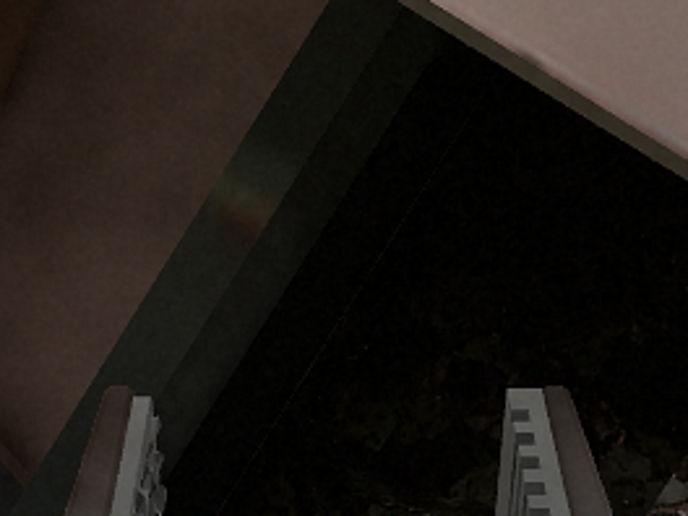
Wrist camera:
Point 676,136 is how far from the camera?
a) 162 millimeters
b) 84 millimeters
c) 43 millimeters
a
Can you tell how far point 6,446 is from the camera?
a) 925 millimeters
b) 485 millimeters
a
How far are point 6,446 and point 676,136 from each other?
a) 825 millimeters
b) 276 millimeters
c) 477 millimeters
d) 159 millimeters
a
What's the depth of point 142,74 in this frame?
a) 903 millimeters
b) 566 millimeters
a
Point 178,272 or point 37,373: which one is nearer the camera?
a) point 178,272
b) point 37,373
a
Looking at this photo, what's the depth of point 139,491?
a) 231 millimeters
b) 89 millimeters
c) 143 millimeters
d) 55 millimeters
c
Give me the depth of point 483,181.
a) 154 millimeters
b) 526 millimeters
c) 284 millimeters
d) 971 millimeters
b
